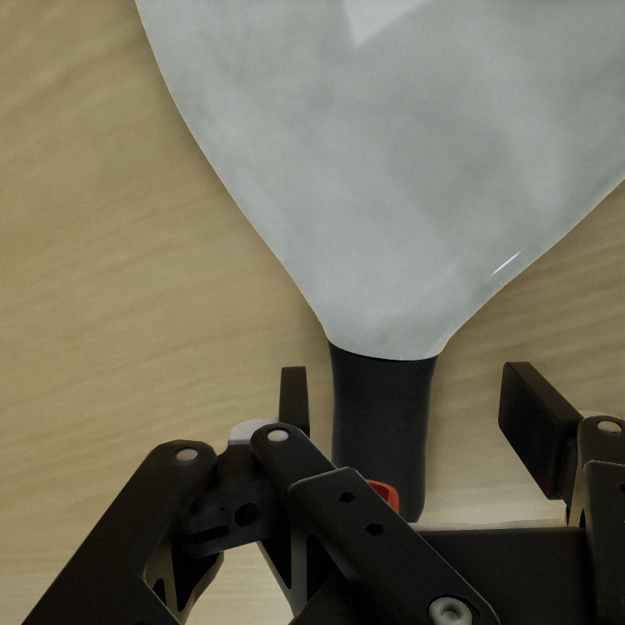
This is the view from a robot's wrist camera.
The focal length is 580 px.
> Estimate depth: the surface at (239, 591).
32.3 cm
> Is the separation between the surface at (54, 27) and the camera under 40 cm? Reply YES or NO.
YES
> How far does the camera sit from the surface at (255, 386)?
23.7 cm
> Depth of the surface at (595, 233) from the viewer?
16.8 cm
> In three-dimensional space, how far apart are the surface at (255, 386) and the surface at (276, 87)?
13.1 cm
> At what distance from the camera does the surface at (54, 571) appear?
37.2 cm
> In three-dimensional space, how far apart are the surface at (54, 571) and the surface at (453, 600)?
37.4 cm
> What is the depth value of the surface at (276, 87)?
13.8 cm
